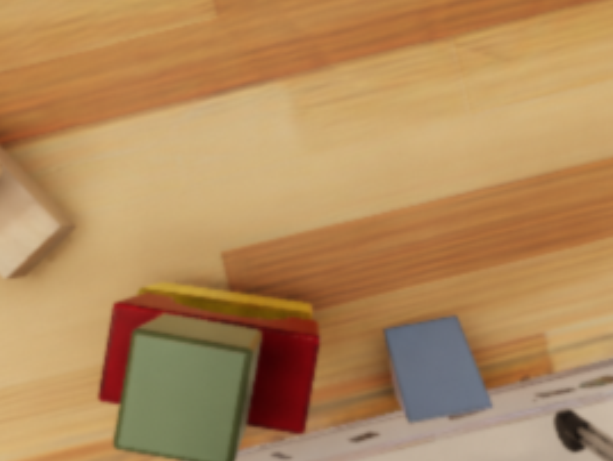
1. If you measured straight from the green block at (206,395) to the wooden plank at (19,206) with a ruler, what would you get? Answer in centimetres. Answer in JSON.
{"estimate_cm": 12.1}
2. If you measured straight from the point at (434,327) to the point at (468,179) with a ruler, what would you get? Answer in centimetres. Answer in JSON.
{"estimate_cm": 6.0}
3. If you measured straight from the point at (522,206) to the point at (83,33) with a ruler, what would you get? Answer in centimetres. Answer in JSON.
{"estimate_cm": 18.6}
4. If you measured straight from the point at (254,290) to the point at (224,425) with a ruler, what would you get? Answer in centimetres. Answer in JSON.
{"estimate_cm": 9.2}
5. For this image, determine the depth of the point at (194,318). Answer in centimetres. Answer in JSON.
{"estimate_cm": 16.0}
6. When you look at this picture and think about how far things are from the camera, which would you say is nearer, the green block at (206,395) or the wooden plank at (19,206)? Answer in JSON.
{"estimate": "green block"}
